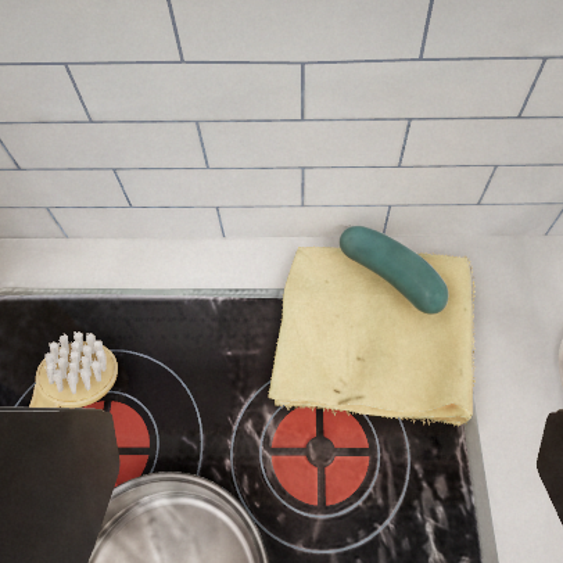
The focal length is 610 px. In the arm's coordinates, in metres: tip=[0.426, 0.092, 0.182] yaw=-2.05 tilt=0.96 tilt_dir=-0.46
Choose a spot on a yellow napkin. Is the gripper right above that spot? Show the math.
Yellow napkin: at (336, 364)
Where the gripper would land: (313, 533)
Error right in the image: about 0.014 m
Error up in the image: about 0.082 m
Image right, in the arm's axes = (cos(yaw), sin(yaw)) = (cos(-2.05), sin(-2.05)) = (-0.461, -0.887)
Image up, in the arm's axes = (-sin(yaw), cos(yaw)) = (0.887, -0.461)
Move = error right * image right + error up * image up = 0.014 * (-0.461, -0.887) + 0.082 * (0.887, -0.461) = (0.066, -0.050) m
New position = tip + move = (0.426, 0.092) + (0.066, -0.050) = (0.492, 0.042) m
Distance to move = sqrt(0.066^2 + (-0.050)^2) = 0.083 m
Lined up (within 0.02 m)? 0.083 >= 0.02, so no
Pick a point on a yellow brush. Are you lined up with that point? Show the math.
Yellow brush: at (74, 387)
Where the gripper would land: (313, 533)
Error right in the image: about -0.120 m
Error up in the image: about 0.064 m
Image right, in the arm's axes = (cos(yaw), sin(yaw)) = (cos(-2.05), sin(-2.05)) = (-0.461, -0.887)
Image up, in the arm's axes = (-sin(yaw), cos(yaw)) = (0.887, -0.461)
Move = error right * image right + error up * image up = -0.120 * (-0.461, -0.887) + 0.064 * (0.887, -0.461) = (0.112, 0.077) m
New position = tip + move = (0.426, 0.092) + (0.112, 0.077) = (0.538, 0.169) m
Distance to move = sqrt(0.112^2 + 0.077^2) = 0.136 m
Lined up (within 0.02 m)? 0.136 >= 0.02, so no
